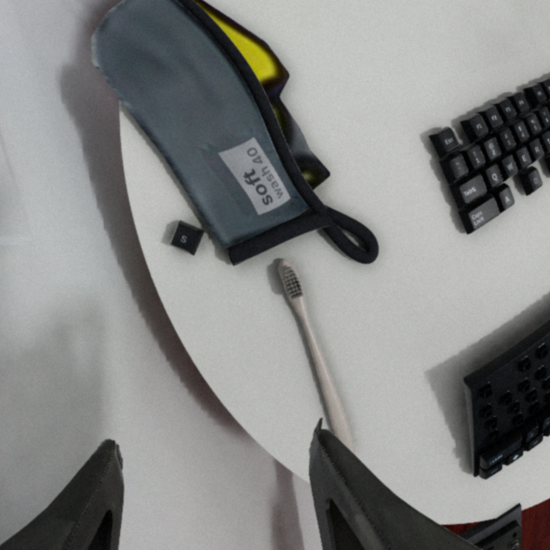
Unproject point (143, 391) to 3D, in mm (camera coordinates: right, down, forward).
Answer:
(-89, 82, 230)

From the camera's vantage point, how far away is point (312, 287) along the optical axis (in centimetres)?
23.9

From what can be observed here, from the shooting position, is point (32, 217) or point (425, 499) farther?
point (425, 499)

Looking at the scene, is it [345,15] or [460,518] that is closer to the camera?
[345,15]

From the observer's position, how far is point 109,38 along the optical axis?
19.5 centimetres

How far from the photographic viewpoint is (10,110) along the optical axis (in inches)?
7.12

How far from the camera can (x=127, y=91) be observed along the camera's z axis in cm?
20.4

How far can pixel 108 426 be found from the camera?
0.565ft

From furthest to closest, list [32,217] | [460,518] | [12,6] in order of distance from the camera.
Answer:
[460,518]
[12,6]
[32,217]

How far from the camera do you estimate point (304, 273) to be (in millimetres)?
238

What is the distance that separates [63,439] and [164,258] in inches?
5.31

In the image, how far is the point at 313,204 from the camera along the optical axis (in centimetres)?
21.8

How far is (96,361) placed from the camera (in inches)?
7.45

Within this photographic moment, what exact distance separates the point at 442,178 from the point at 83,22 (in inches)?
24.43

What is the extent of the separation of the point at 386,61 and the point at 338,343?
7.96 inches

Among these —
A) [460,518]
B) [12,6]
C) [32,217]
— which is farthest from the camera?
[460,518]

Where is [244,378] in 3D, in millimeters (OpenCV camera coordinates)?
(-20, 73, 247)

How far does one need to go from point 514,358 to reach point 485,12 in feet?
0.902

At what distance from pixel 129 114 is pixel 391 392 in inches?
10.84

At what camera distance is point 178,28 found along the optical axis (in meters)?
0.193

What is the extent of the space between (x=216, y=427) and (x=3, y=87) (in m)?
0.353

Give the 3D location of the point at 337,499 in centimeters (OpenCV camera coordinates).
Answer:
(1.7, 5.3, 7.4)
